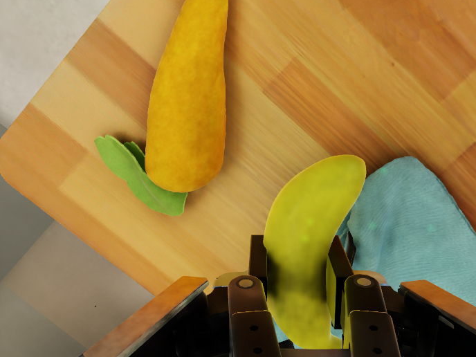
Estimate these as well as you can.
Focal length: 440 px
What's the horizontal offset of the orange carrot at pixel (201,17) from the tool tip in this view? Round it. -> left by 4 cm
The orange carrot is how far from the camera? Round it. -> 20 cm
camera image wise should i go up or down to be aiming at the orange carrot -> up
